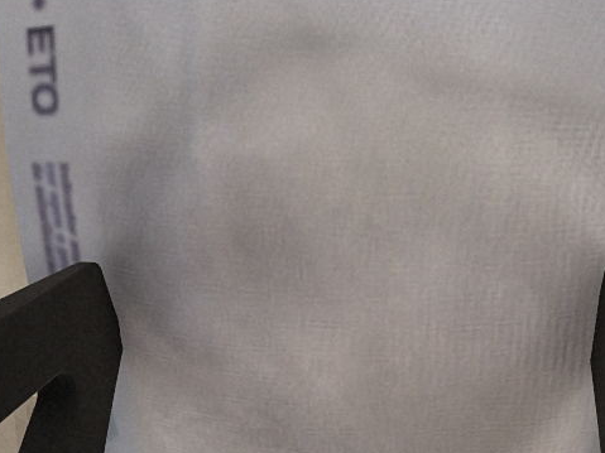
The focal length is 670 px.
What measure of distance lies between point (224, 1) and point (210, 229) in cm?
2.6

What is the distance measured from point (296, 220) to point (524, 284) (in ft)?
0.091

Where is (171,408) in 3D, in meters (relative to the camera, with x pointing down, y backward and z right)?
(0.025, -0.091, -0.019)

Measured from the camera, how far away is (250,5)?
0.074 meters

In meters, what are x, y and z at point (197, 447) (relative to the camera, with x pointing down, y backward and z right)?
(0.031, -0.091, -0.016)

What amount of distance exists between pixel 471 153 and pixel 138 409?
0.060 meters

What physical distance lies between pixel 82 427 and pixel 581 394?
65mm

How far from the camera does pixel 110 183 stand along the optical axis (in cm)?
8.3

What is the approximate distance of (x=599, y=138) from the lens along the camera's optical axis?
7.2cm

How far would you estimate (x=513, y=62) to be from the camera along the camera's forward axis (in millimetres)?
70

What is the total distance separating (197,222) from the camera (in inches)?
3.11

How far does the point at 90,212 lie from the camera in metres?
0.086

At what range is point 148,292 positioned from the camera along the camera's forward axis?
0.085m

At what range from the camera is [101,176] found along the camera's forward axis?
0.083m

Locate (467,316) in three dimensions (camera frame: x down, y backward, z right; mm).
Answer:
(10, -76, 19)

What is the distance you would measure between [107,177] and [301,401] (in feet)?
0.123

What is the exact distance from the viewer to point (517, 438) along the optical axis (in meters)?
0.082
